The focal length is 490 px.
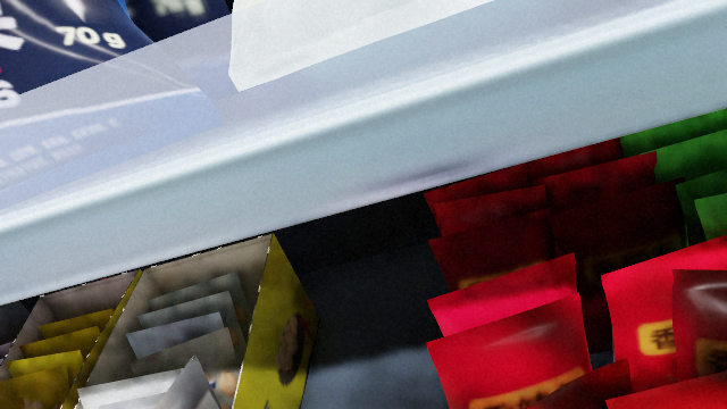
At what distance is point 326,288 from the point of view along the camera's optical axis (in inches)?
25.06

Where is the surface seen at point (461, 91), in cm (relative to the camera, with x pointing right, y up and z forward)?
(2.7, 3.1, 13.6)

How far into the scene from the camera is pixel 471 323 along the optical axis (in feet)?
1.052

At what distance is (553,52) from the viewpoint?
13.0 cm

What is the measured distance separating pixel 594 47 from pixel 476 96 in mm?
32

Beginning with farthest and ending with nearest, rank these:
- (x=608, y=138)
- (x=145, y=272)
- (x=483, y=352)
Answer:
(x=145, y=272) → (x=483, y=352) → (x=608, y=138)

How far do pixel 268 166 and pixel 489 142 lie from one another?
66 mm

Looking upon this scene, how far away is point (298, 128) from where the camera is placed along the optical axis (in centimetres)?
14.6

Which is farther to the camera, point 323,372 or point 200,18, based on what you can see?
point 323,372

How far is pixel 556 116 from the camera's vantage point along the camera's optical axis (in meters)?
0.137

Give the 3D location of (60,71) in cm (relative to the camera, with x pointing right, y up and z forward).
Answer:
(-10.4, 4.6, 17.0)

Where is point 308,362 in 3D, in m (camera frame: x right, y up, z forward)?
(-0.058, -0.165, 0.514)

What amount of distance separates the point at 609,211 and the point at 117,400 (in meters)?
0.427

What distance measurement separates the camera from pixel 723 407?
0.215 m

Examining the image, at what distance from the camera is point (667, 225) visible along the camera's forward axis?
0.362 metres

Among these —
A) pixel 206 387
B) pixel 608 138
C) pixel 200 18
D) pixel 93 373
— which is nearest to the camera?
pixel 608 138

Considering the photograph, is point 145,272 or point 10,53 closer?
point 10,53

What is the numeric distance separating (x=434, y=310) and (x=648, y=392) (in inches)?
5.14

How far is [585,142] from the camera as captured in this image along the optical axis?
0.458ft

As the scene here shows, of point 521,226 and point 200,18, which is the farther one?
point 521,226

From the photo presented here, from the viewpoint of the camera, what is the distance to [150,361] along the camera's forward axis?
1.472 feet

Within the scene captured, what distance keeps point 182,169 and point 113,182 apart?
0.099 feet

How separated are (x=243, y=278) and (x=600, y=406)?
40.8 cm
